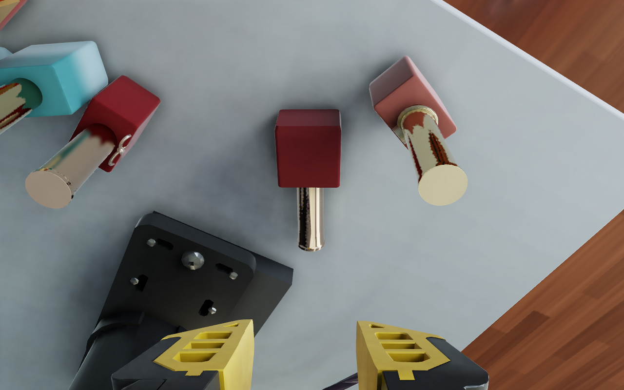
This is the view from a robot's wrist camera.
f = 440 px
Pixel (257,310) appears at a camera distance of 28cm.
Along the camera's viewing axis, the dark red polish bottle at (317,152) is 20cm out.
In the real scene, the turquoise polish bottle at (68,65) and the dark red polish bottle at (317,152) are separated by 11cm, point to point.
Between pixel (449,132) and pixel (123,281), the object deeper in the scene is pixel (123,281).
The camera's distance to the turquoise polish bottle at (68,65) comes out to 18cm.
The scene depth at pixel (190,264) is 24cm.
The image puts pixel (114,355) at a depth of 24cm.
